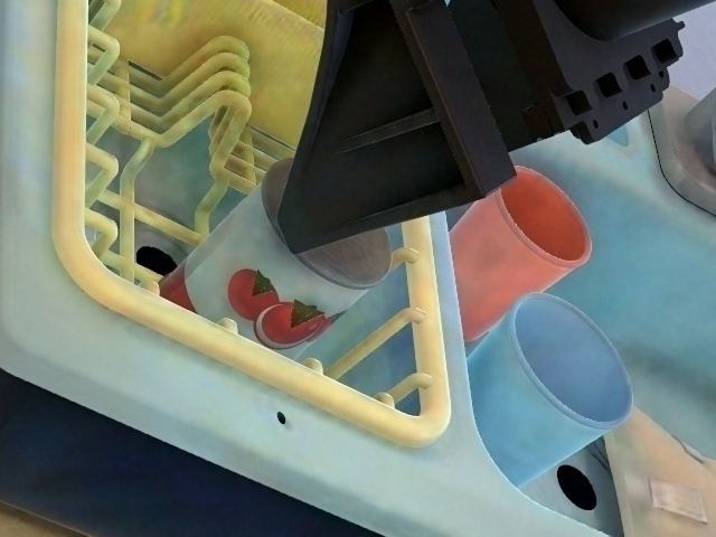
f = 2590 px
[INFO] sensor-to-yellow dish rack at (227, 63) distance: 0.808 meters.
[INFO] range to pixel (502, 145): 0.676 meters.
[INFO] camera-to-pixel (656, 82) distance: 0.718 meters.
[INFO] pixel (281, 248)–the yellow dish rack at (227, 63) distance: 0.093 meters.
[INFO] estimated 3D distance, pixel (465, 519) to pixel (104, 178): 0.139 meters.
